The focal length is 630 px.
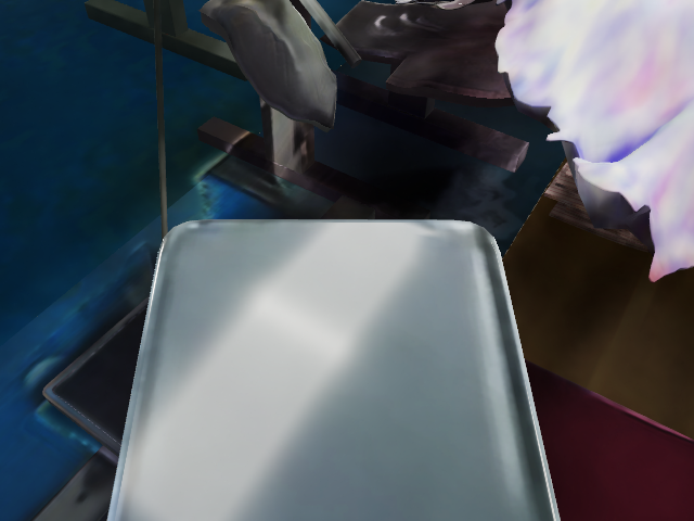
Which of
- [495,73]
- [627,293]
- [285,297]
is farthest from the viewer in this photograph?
[495,73]

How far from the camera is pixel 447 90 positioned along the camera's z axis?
0.52 meters

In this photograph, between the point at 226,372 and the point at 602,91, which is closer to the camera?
the point at 226,372

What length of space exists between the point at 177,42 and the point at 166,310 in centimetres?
136.0

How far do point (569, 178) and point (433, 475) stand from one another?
370 mm

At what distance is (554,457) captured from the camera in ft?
1.05

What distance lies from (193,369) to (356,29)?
0.56 metres

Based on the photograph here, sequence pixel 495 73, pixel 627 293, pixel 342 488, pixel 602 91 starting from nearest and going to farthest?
pixel 342 488 → pixel 602 91 → pixel 627 293 → pixel 495 73

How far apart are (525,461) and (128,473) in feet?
0.22

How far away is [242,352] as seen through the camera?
12.2 cm

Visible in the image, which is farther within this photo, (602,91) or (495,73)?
(495,73)

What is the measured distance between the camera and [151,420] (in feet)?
0.37

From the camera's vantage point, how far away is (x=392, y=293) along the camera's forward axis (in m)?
0.13

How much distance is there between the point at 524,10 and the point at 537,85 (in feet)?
0.15

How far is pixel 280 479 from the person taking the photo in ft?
0.35

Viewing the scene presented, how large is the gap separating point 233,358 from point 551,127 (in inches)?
10.31

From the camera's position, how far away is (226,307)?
0.13 metres

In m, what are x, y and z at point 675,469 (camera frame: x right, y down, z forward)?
(0.164, 0.105, 0.318)

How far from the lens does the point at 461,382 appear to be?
11.9 cm

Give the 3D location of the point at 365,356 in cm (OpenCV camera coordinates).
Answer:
(0.4, 1.8, 12.2)

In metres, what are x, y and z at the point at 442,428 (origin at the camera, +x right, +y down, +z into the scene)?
(0.017, 0.030, 0.113)

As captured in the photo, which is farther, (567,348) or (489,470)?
(567,348)

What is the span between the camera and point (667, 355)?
0.39 m
